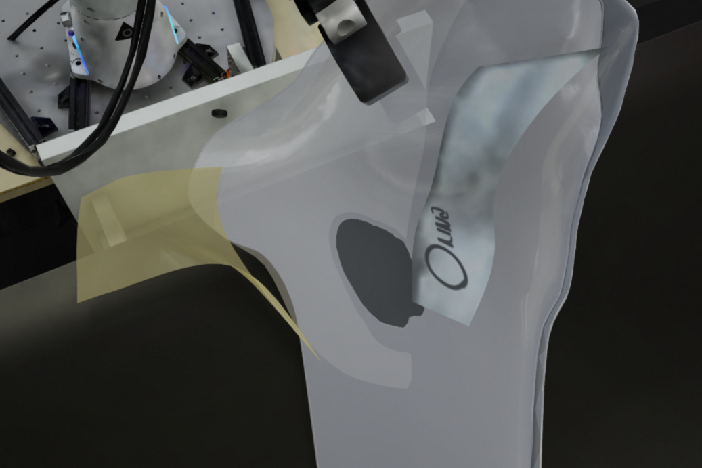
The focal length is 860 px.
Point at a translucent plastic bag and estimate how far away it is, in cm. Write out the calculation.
Position in the image: (392, 238)
Edge pixels: (150, 172), (573, 262)
Size in the image = √((573 - 150)² + (262 - 172)²) = 432 px
Real size ≈ 18.0 cm
Depth = focal length × real size / size in the image = 860 × 18.0 / 432 = 35.8 cm
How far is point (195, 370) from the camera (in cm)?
35.5
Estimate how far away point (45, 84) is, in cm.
138.8
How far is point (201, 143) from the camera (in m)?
0.709
